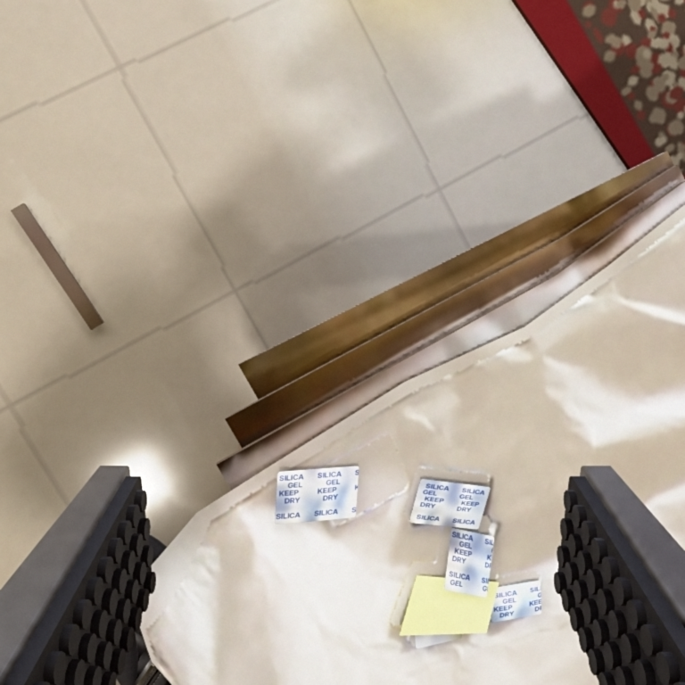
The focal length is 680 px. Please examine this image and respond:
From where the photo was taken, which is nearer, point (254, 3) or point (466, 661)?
point (466, 661)

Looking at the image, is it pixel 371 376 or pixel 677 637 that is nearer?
pixel 677 637

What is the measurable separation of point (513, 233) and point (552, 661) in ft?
0.831

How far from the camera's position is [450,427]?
38.2cm

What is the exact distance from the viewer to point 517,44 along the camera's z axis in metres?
0.928

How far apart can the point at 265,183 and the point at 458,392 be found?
1.855ft

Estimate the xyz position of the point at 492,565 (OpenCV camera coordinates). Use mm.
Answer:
(86, 128, 390)

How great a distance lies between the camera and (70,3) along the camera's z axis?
818mm

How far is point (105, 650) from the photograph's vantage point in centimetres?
8.3

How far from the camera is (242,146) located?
33.98 inches

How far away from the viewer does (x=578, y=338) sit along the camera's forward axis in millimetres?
394

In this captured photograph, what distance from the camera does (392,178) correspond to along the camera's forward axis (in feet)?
2.959

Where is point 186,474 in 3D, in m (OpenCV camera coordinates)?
(-0.198, 0.169, 0.866)

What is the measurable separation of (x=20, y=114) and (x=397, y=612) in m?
0.733

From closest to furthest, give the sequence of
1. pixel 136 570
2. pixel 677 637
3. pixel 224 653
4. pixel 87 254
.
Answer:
pixel 677 637, pixel 136 570, pixel 224 653, pixel 87 254

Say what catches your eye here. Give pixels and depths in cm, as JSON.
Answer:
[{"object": "silica gel packet", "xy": [302, 495], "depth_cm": 36.2}]

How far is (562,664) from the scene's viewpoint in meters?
0.401

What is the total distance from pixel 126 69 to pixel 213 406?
42.9 centimetres
